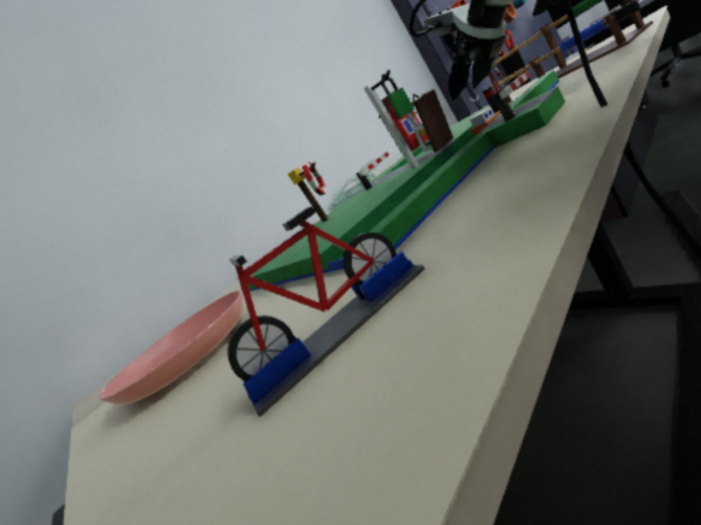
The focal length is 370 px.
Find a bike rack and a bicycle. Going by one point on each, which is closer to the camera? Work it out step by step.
Bike rack: pixel (285, 361), depth ~ 24.6 cm
Bicycle: pixel (369, 258), depth ~ 28.4 cm
Comparison: 24.6 < 28.4
Closer: bike rack
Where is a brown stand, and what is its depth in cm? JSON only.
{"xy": [637, 20], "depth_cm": 68.9}
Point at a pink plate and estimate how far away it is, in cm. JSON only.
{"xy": [161, 369], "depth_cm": 37.6}
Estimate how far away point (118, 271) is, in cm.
76.1
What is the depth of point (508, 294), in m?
0.191
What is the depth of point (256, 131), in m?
1.029
